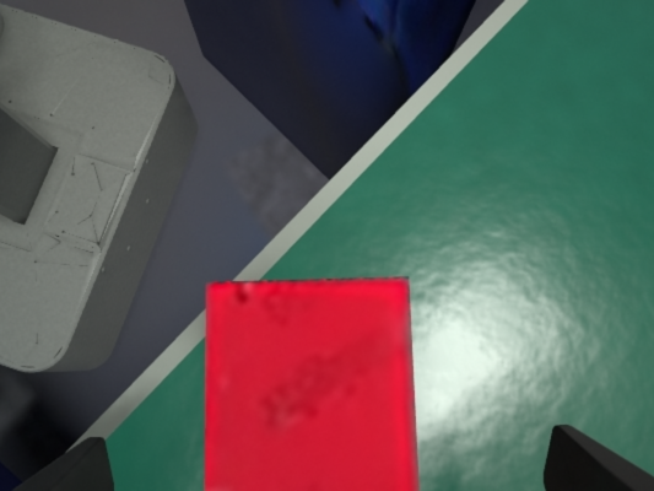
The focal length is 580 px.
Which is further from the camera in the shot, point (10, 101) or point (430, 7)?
point (10, 101)

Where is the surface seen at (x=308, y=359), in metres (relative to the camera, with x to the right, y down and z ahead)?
(-0.005, 0.028, 0.146)

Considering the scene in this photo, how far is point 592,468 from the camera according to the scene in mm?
92

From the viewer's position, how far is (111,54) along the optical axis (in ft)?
2.897

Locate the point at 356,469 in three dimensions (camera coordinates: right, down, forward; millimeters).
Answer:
(7, 54, 141)

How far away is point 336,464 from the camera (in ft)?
0.463

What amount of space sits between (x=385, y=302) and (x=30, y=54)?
36.07 inches

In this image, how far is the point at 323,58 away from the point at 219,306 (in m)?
0.616

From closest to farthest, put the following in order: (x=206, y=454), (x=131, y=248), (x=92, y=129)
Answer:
(x=206, y=454)
(x=92, y=129)
(x=131, y=248)

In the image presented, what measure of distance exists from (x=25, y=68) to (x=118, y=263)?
1.062 ft

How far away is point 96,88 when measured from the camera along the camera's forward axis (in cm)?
87.1

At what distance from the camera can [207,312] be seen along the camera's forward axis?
0.484 feet

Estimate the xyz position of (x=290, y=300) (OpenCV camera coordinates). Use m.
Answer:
(-0.009, 0.014, 0.149)

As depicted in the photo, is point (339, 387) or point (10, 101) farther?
point (10, 101)

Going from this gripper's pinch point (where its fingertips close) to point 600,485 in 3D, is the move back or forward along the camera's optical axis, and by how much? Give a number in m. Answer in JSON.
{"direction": "back", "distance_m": 0.021}

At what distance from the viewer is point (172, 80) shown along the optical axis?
87.7 centimetres

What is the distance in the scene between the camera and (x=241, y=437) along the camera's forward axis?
14.2 cm

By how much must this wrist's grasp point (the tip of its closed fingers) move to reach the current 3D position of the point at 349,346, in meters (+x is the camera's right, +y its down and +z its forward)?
(0.006, -0.015, 0.036)

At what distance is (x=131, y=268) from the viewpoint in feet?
3.098

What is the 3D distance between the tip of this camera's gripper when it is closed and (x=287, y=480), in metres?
0.035

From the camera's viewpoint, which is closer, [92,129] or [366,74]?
[366,74]

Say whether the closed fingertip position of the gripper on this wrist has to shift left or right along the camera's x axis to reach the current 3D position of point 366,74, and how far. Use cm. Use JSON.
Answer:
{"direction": "right", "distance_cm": 4.4}

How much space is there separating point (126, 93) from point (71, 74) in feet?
0.294

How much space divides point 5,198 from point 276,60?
1.361 ft

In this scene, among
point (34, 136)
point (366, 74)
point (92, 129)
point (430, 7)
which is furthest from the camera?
point (92, 129)

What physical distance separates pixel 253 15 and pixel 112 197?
32.4 centimetres

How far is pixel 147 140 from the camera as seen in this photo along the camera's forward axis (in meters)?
0.857
